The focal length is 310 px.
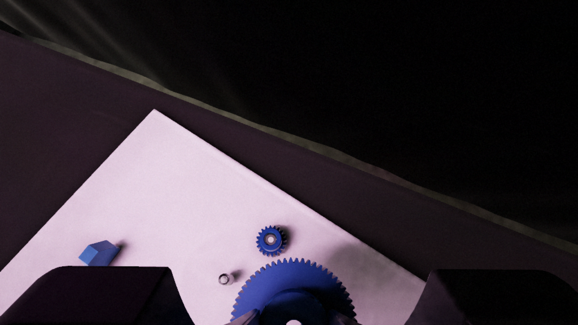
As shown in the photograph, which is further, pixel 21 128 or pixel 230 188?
pixel 21 128

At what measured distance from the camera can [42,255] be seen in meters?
0.231

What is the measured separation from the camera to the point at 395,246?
240mm

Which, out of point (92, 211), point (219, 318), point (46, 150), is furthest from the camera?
point (46, 150)

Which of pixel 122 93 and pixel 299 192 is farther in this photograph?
pixel 122 93

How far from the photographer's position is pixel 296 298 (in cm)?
14.5

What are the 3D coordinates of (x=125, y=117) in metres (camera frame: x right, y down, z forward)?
(-0.148, -0.041, 0.281)

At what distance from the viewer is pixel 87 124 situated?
0.278 m

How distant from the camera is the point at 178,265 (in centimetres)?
22.8

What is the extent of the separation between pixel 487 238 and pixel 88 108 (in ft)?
1.170

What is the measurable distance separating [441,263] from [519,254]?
61 millimetres

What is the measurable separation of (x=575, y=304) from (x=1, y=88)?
406 mm

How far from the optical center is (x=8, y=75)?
29.7 centimetres

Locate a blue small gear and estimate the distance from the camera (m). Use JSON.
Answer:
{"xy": [281, 241], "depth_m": 0.225}

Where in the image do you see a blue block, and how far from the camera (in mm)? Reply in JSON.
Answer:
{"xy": [101, 257], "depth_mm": 212}

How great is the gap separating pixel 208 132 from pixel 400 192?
172 mm

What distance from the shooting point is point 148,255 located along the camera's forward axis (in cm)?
23.1

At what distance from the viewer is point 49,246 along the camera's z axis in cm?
23.3

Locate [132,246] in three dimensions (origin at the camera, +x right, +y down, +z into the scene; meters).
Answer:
(-0.117, 0.063, 0.233)
